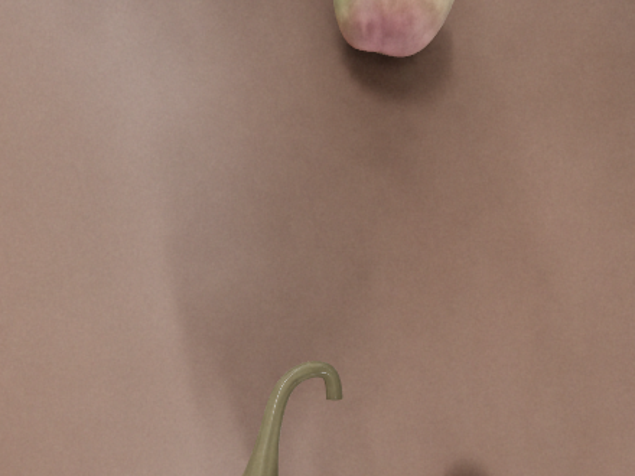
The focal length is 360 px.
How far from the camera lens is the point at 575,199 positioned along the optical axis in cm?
30.3

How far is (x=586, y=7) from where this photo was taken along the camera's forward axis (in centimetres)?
34.8

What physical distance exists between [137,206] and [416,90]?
0.23 meters

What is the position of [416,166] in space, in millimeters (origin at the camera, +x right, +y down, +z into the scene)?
(67, -46, 298)

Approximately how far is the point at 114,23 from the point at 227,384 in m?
0.30

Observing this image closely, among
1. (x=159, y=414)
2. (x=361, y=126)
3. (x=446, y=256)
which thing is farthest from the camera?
(x=361, y=126)

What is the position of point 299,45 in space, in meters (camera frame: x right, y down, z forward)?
(-0.021, -0.141, 0.317)

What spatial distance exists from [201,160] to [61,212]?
0.11 meters

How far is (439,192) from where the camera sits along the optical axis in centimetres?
29.4

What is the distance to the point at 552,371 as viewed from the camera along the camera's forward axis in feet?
0.87

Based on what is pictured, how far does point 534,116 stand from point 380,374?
224mm

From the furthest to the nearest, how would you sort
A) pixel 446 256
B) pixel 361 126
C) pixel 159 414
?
pixel 361 126, pixel 446 256, pixel 159 414

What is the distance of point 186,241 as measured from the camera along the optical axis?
263 mm

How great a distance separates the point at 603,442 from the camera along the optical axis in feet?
0.83

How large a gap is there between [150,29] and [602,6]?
34.6 cm

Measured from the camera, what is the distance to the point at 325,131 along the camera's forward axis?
0.30 m

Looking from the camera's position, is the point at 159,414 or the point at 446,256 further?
the point at 446,256

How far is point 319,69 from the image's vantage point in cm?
31.2

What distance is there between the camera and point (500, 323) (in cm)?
27.0

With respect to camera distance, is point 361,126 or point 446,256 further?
point 361,126

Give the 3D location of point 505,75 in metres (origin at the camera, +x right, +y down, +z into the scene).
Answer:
(0.134, -0.112, 0.326)

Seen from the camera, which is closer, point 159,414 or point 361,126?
point 159,414

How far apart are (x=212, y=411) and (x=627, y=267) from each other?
311mm
